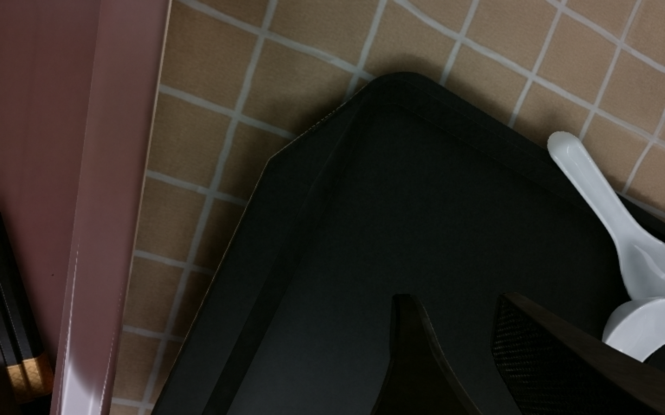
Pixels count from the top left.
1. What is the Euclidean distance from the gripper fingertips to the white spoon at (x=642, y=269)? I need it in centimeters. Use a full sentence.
The gap between the jaw tips and the white spoon at (x=642, y=269) is about 20.1 centimeters.
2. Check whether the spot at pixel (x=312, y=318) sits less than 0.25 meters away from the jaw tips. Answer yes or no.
Yes.
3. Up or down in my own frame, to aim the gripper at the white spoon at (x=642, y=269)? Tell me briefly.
Go down.
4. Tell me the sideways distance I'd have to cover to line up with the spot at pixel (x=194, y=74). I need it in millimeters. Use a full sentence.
To be in line with the spot at pixel (x=194, y=74), the fingertips should slide 99 millimeters to the left.
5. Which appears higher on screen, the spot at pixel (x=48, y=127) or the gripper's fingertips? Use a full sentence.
In the photo, the spot at pixel (x=48, y=127) appears higher than the gripper's fingertips.
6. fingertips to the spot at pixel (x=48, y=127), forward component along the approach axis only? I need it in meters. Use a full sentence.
The remaining forward travel before the fingers are even with the spot at pixel (x=48, y=127) is 0.063 meters.
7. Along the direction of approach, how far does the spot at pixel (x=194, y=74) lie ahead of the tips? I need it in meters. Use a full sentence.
In the pointing direction, the distance still to close between the jaws and the spot at pixel (x=194, y=74) is 0.083 meters.
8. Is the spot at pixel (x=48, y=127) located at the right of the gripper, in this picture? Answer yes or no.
No.
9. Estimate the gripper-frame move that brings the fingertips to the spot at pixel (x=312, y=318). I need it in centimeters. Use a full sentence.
You'd move 4.7 centimeters to the left, 5.1 centimeters down and 7.2 centimeters forward.
